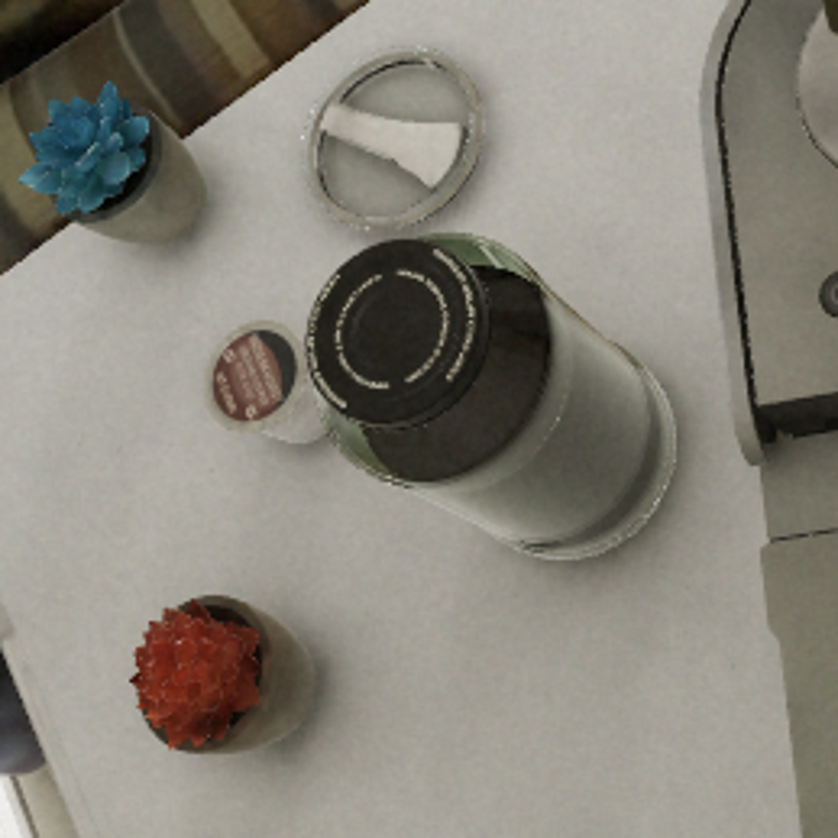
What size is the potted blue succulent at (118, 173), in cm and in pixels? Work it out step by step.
Actual size ≈ 8.2 cm
Edges: (51, 122), (190, 228)
Size in the image = √((190 - 51)² + (228 - 122)²) = 175 px
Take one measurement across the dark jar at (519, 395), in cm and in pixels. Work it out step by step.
Actual size ≈ 8.3 cm
Edges: (446, 507), (575, 312)
Size in the image = √((575 - 446)² + (507 - 312)²) = 234 px
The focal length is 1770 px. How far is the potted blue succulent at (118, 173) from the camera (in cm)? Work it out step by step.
Depth = focal length × actual size / size in the image = 1770 × 8.2 / 175 = 82.9 cm
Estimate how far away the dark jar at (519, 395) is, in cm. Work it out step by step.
Depth = focal length × actual size / size in the image = 1770 × 8.3 / 234 = 62.8 cm
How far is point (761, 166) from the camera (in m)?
0.420
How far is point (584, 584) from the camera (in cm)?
71.9
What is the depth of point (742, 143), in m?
0.424
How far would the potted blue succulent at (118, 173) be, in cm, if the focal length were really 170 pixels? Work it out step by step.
Depth = focal length × actual size / size in the image = 170 × 8.2 / 175 = 8.0 cm
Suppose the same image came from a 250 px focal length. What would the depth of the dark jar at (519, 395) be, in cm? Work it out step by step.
Depth = focal length × actual size / size in the image = 250 × 8.3 / 234 = 8.9 cm
